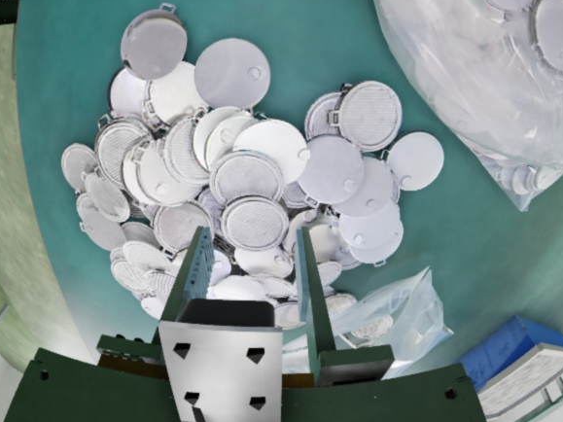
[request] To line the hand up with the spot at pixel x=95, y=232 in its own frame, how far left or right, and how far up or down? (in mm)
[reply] 133 mm to the left; 25 mm down
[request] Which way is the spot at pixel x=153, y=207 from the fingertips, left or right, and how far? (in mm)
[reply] 70 mm to the left
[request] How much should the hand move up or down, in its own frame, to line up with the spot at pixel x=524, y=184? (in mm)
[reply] 31 mm up
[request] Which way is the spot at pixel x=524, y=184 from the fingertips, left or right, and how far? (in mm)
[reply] 202 mm to the right
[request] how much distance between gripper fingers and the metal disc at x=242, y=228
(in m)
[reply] 0.015 m
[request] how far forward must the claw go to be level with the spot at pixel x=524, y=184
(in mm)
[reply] 17 mm
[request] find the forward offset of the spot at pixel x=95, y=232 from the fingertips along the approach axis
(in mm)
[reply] 34 mm
